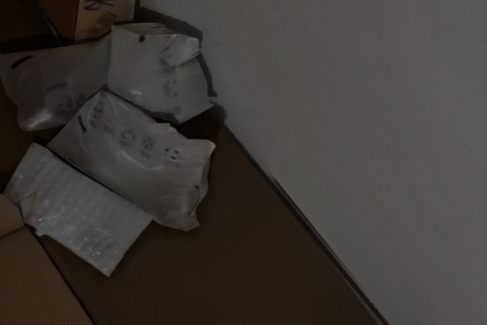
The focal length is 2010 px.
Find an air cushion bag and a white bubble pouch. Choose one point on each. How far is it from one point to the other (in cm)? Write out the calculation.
Air cushion bag: at (129, 166), depth: about 190.9 cm
White bubble pouch: at (102, 240), depth: about 190.7 cm
Gap in the image plane: about 7.5 cm
Depth gap = 190.9 - 190.7 = 0.2 cm
Distance = sqrt(gap in the image plane^2 + depth gap^2) = sqrt(7.5^2 + 0.2^2) = 7.5 cm
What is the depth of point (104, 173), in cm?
193.4
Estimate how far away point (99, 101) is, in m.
1.926
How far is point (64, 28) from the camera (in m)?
2.042
